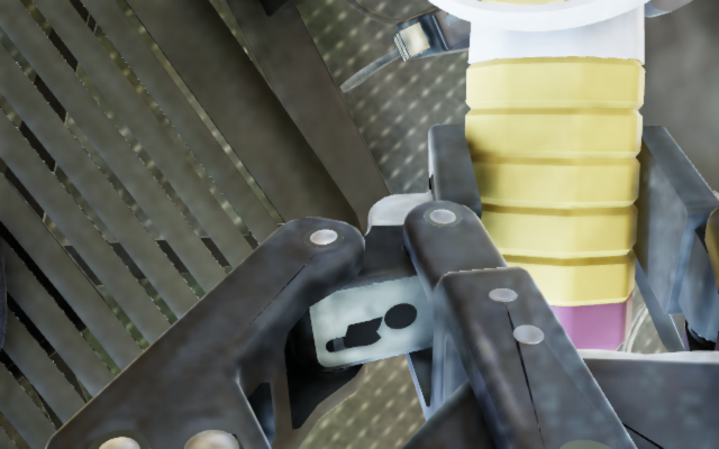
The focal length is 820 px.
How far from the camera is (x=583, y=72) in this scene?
0.14 meters

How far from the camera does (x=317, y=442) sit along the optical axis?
1.03 metres

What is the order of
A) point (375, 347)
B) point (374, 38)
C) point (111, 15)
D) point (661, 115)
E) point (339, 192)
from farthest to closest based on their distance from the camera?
point (374, 38)
point (339, 192)
point (111, 15)
point (661, 115)
point (375, 347)

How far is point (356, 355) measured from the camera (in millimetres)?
130

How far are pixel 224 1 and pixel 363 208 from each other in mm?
278

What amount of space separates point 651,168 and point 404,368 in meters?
0.94

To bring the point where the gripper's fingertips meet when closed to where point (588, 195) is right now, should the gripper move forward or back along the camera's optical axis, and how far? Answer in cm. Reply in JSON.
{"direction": "back", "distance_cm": 2.5}

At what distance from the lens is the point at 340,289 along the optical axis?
0.12 metres

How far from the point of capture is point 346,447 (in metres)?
1.05

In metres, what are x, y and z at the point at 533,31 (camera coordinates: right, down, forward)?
(0.031, -0.034, 0.146)

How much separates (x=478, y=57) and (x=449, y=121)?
3.055 ft

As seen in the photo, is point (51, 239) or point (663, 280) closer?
point (663, 280)

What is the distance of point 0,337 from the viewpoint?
511mm

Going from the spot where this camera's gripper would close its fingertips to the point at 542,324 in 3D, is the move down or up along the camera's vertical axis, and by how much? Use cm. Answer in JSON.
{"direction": "down", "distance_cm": 2.4}

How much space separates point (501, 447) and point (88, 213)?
91.0 cm

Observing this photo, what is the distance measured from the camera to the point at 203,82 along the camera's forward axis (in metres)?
0.56

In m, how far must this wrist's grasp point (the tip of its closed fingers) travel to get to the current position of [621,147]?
0.03

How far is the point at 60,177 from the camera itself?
923 mm

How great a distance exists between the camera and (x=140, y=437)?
8.8 cm

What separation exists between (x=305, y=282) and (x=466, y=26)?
0.29 metres

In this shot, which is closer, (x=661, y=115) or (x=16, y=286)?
(x=661, y=115)

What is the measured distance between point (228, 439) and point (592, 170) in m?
0.09

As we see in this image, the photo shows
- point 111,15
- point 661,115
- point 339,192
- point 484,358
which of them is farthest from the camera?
point 339,192

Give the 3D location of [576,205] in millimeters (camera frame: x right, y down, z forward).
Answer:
(39, -3, 147)

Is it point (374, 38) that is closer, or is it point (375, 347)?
point (375, 347)

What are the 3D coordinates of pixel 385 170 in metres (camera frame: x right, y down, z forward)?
(0.034, -0.070, 1.050)

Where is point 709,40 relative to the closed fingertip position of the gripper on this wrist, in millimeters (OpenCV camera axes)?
(122, -71, 203)
